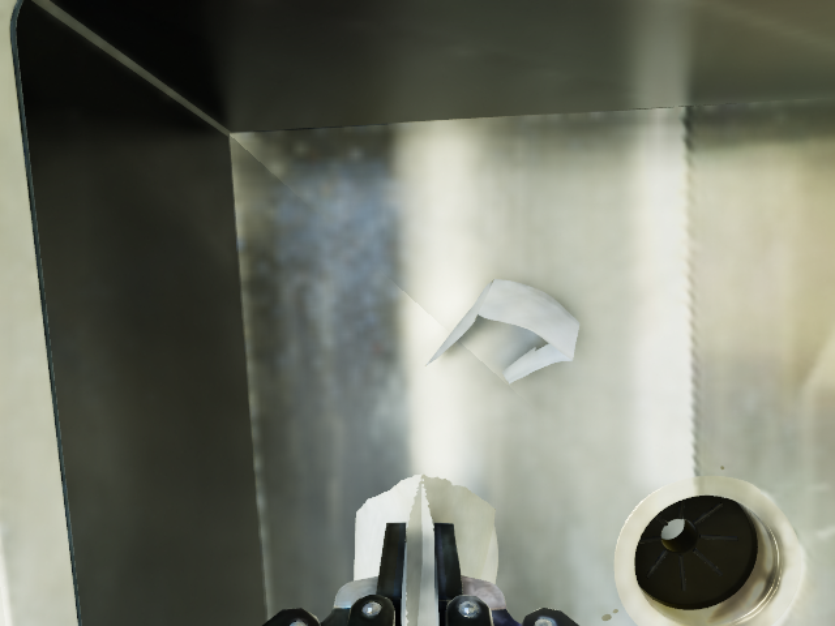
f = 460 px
Question: Right or left: which way to slide the gripper toward the paper napkin at [517, 307]?
Answer: right

Question: How far does the camera sit from the paper napkin at [517, 307], in cm?
Answer: 24.5 centimetres

